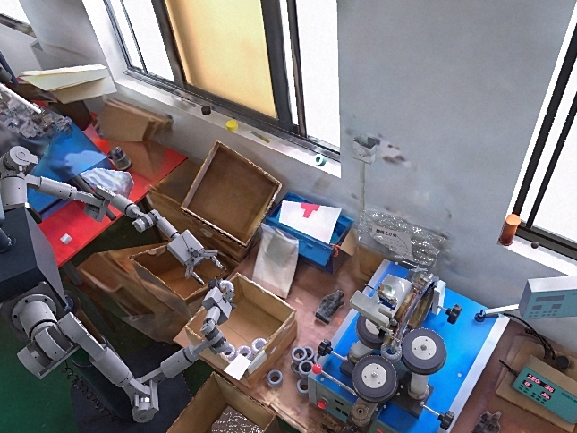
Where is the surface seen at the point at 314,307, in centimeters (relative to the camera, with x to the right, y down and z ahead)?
(10.9, 38.4, 231.5)

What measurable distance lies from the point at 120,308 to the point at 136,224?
0.815m

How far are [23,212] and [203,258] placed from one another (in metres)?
0.618

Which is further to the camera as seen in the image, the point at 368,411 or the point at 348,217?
the point at 348,217

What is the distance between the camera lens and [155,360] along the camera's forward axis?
2.740 m

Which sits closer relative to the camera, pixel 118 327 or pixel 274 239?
pixel 274 239

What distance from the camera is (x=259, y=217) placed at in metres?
2.467

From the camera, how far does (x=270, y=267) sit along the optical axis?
7.748ft

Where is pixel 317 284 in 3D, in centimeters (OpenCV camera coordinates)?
(12.4, 29.8, 238.6)

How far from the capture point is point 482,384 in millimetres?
2036

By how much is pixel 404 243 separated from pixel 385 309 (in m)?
0.799

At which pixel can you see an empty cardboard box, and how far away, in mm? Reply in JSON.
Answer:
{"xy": [238, 200], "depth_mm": 2453}

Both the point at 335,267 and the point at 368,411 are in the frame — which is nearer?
the point at 368,411

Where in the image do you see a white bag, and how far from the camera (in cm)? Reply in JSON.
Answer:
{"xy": [267, 265], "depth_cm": 236.7}

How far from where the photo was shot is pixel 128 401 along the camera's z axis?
241.9 centimetres

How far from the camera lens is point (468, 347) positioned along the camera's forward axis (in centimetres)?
188.2

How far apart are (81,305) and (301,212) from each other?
1679 mm

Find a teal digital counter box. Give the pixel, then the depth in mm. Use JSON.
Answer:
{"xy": [563, 394], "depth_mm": 1885}

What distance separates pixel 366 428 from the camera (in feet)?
5.719

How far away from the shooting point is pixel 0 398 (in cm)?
296.2
